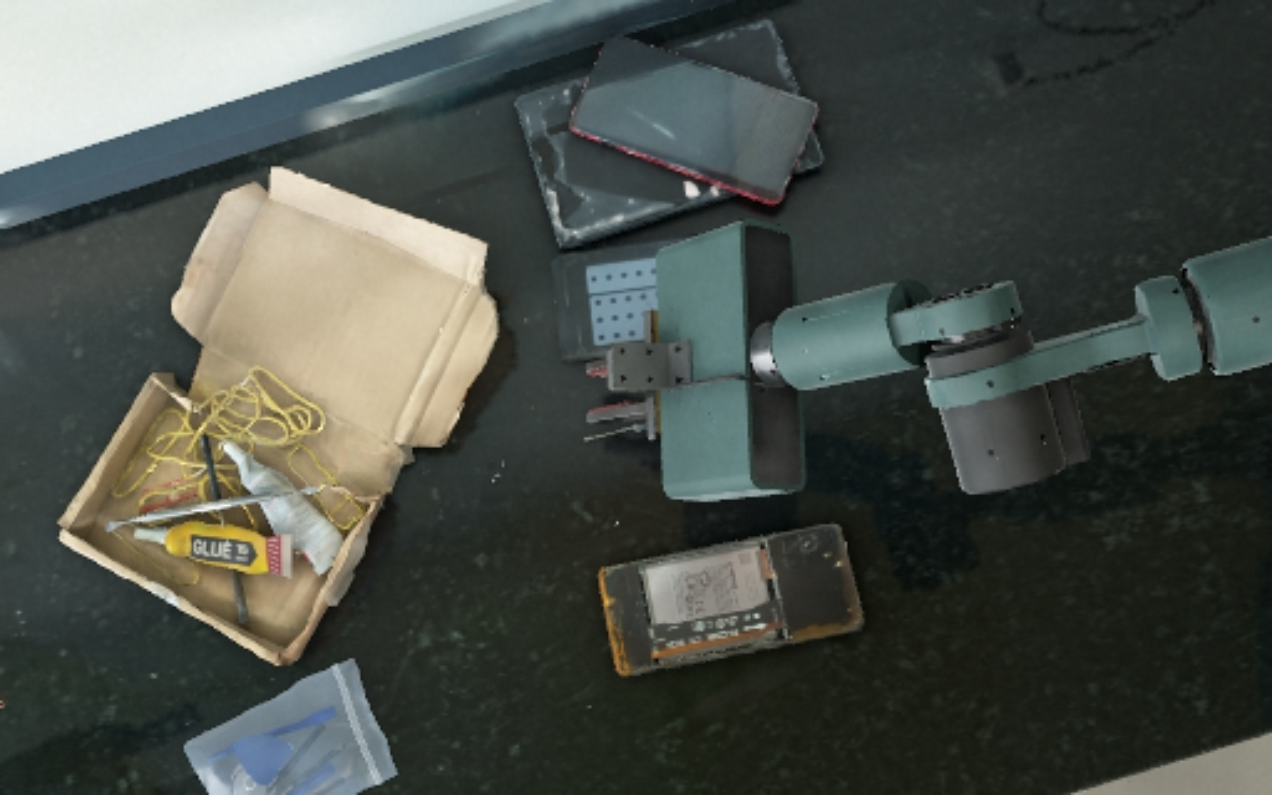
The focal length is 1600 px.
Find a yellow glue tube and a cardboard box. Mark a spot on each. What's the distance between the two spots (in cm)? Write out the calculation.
Yellow glue tube: pixel (204, 540), depth ≈ 104.0 cm
Cardboard box: pixel (386, 341), depth ≈ 106.2 cm
Gap in the image plane ≈ 17.3 cm
Depth gap = 106.2 - 104.0 = 2.2 cm
Total distance = sqrt(gap in the image plane^2 + depth gap^2) = sqrt(17.3^2 + 2.2^2) = 17.4 cm
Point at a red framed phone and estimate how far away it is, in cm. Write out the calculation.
Location: (744, 140)
Edge pixels: (589, 78), (799, 156)
Size in the image = sqrt((799 - 589)^2 + (156 - 78)^2) = 224 px
Actual size ≈ 15.4 cm
Distance from the camera = focal length * actual size / size in the image = 1600 * 15.4 / 224 = 110.0 cm
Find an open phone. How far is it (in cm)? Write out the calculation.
Location: (816, 562)
Edge pixels: (606, 624), (851, 575)
Size in the image = sqrt((851 - 606)^2 + (624 - 575)^2) = 250 px
Actual size ≈ 15.9 cm
Distance from the camera = focal length * actual size / size in the image = 1600 * 15.9 / 250 = 101.8 cm
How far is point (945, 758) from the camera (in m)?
0.994
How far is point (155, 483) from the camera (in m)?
1.071
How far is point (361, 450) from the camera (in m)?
1.064
